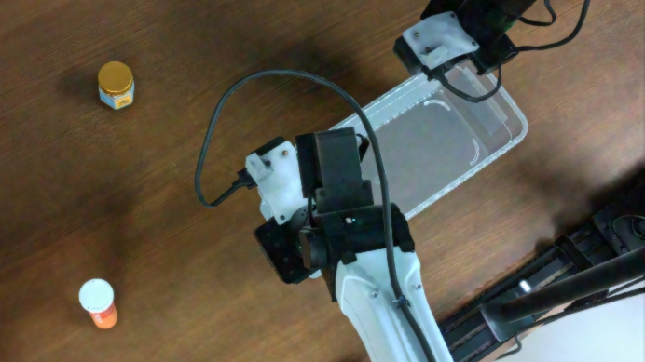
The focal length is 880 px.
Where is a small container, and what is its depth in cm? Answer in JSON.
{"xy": [124, 99], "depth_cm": 105.8}
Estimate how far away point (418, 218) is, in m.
1.091
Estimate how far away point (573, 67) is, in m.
1.178
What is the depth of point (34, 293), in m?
1.006
